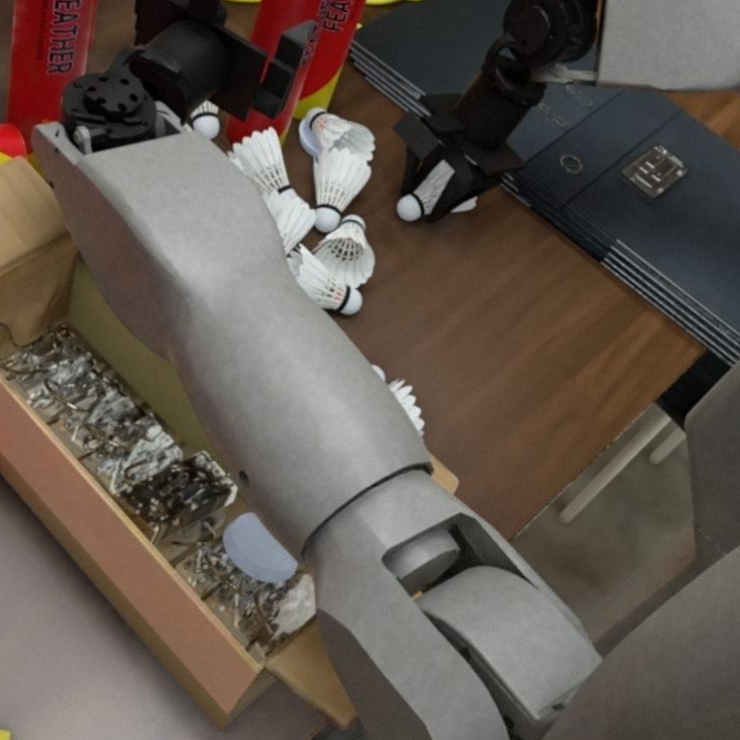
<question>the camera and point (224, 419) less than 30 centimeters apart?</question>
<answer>nope</answer>
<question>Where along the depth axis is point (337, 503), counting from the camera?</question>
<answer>roughly 60.2 centimeters</answer>
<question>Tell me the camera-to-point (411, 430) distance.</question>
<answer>roughly 63.8 centimeters</answer>
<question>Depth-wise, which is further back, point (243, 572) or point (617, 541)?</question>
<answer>point (617, 541)</answer>
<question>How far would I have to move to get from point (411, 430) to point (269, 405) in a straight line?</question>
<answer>roughly 8.2 centimeters</answer>
